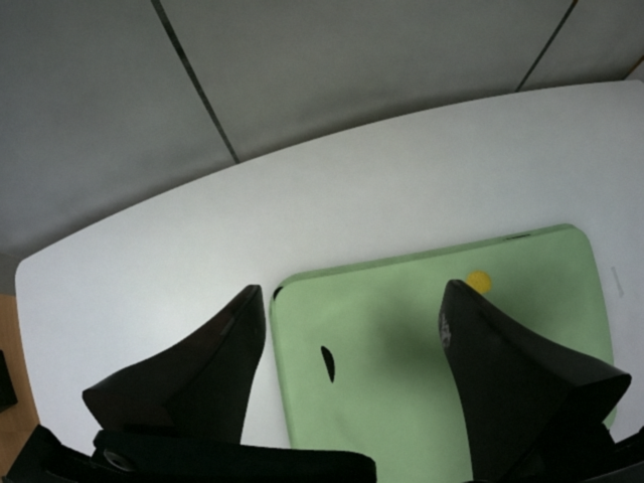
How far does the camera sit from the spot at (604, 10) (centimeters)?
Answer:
22.6 cm.
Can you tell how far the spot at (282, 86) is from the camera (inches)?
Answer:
10.6 in.
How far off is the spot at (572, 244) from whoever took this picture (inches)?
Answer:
11.3 in.
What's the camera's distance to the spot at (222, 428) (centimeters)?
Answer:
7.2 cm.
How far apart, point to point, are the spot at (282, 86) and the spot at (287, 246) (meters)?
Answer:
0.150 m.
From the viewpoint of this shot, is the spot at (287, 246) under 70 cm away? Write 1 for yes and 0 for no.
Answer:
1
